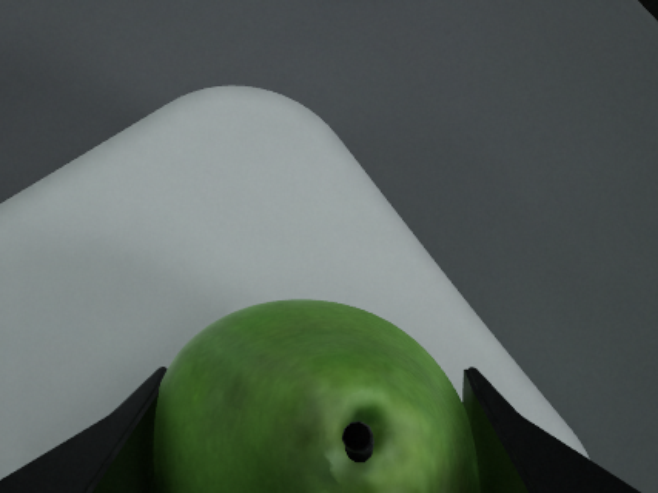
* **the spot at pixel [2, 361] distance from lens:** 24 cm
* **direct distance the spot at pixel [413, 207]–the spot at pixel [248, 441]:** 24 cm
* **how much farther the spot at pixel [130, 322] is than the spot at pixel [248, 441]:** 9 cm
* **the spot at pixel [304, 241] depth beyond the spot at pixel [574, 462]:** 11 cm
* **distance from the spot at pixel [574, 462] to the spot at pixel [130, 322]:** 13 cm
* **lens-to-spot at pixel [413, 207] distance:** 39 cm
* **camera depth of the spot at pixel [28, 54]:** 37 cm
